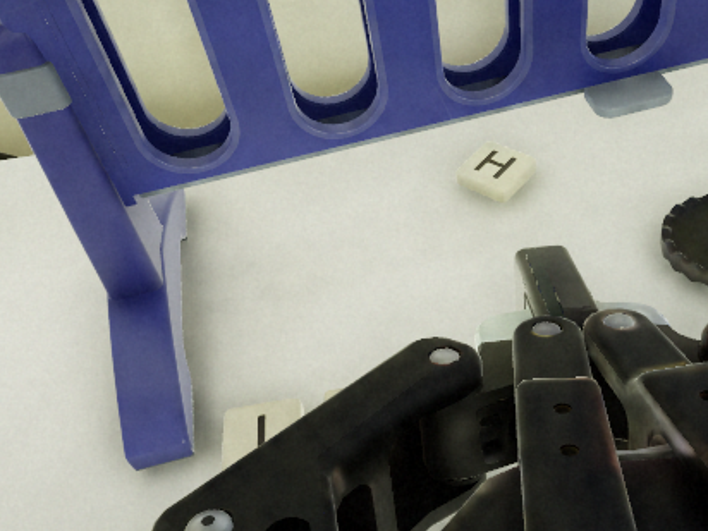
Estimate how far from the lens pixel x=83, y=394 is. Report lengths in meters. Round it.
About 0.21 metres from the camera.
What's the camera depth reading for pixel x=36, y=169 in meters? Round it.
The depth is 0.28 metres.
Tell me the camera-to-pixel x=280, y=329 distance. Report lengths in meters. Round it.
0.21 metres, roughly.
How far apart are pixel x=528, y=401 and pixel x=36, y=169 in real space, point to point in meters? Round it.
0.24 metres or so.
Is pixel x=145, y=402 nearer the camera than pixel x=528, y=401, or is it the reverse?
The closer one is pixel x=528, y=401.
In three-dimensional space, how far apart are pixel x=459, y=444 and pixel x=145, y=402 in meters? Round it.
Straight line: 0.09 metres.
